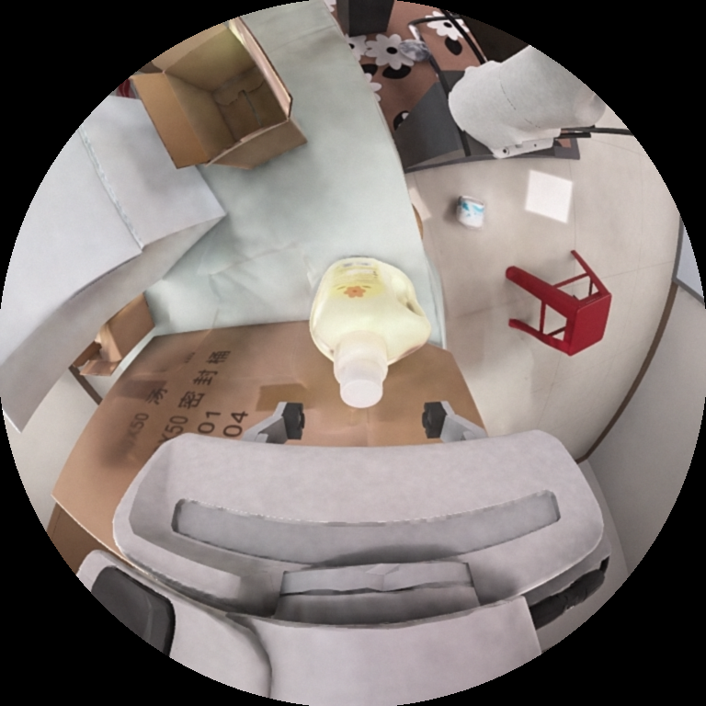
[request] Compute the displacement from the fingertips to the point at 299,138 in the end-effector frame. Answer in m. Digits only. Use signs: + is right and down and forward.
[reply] (-0.084, -0.280, 0.224)
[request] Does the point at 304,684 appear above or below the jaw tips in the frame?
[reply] below
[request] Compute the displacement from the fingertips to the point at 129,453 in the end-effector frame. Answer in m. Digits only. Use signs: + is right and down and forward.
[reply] (-0.343, 0.138, 0.033)
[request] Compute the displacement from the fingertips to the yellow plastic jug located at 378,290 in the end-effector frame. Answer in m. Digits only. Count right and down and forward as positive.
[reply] (0.025, -0.048, 0.181)
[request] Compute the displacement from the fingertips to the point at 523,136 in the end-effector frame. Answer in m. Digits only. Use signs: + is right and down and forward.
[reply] (0.233, -0.302, 0.163)
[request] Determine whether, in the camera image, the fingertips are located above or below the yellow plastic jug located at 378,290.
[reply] below
